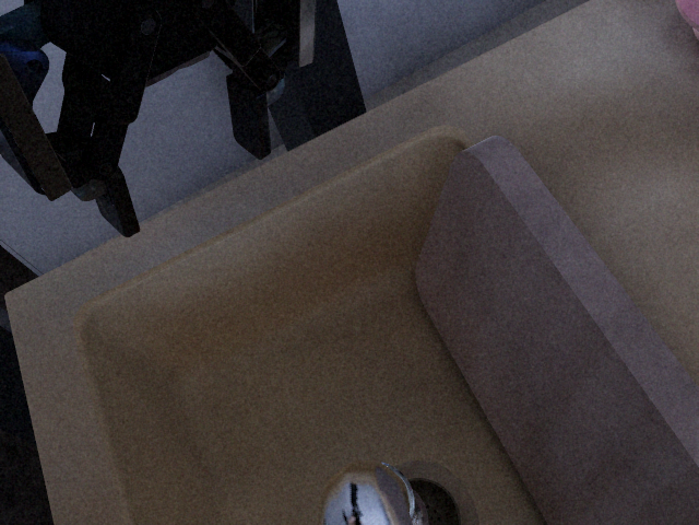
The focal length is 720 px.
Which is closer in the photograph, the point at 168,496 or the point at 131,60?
the point at 131,60

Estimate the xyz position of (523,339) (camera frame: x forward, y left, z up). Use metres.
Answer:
(0.532, -0.130, -0.057)

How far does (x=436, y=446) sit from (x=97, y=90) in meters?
0.469

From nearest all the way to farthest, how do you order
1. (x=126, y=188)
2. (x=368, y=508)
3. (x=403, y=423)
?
(x=368, y=508) → (x=126, y=188) → (x=403, y=423)

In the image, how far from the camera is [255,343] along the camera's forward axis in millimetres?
701

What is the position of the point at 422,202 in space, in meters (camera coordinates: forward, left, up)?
(0.659, -0.067, 0.055)

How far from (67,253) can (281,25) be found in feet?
4.491

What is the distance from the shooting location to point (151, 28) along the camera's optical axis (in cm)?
24.3

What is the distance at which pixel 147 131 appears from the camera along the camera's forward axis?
140.1 cm

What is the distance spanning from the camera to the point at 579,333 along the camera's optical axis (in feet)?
1.532

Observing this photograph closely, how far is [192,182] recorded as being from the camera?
5.130 feet

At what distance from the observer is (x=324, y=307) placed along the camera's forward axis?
2.311ft

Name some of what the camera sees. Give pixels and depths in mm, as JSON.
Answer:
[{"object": "long flat board", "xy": [549, 406], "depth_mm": 523}]

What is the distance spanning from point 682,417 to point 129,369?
436 mm

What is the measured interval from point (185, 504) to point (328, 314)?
8.77 inches

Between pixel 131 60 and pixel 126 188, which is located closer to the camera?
pixel 131 60

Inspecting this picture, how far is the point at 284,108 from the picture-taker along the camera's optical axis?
112.8 cm

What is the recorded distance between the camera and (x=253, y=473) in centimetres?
64.9
